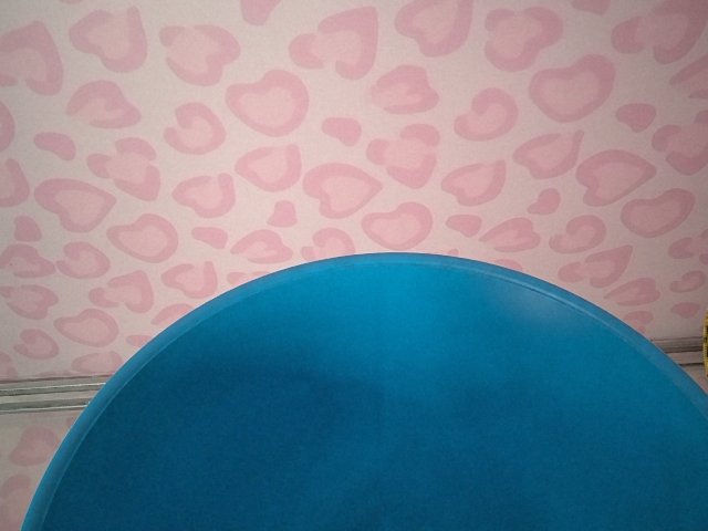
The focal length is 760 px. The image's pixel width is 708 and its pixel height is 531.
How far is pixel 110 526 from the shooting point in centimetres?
10.0

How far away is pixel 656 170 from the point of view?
2.421 ft

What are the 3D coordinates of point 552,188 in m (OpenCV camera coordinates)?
(0.196, -0.076, 0.754)

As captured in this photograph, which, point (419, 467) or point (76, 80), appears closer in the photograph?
point (419, 467)

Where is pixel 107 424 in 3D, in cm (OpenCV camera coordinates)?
(-3.0, 1.9, 9.4)

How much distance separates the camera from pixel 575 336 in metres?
0.103

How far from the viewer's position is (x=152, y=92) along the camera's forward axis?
665 mm

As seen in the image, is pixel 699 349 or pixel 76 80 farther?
pixel 699 349

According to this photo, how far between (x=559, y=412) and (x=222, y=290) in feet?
2.520

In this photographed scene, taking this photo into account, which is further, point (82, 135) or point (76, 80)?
point (82, 135)

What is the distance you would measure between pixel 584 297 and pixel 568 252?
86mm

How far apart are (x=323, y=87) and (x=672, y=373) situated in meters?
0.597

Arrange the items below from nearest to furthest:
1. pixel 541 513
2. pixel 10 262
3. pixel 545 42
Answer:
pixel 541 513
pixel 545 42
pixel 10 262

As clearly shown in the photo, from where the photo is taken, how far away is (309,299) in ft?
0.356

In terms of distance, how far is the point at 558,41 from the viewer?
0.628m

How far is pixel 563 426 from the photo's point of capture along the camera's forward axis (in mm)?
117

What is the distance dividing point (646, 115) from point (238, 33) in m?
0.367

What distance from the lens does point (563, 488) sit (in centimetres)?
12.7

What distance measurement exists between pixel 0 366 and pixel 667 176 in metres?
0.807

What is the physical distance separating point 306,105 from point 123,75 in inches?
6.24

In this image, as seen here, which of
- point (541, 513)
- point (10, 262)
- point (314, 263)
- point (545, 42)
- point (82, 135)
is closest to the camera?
point (314, 263)

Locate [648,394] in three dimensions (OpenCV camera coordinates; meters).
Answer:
(0.038, 0.016, 0.097)

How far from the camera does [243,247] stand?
0.813m
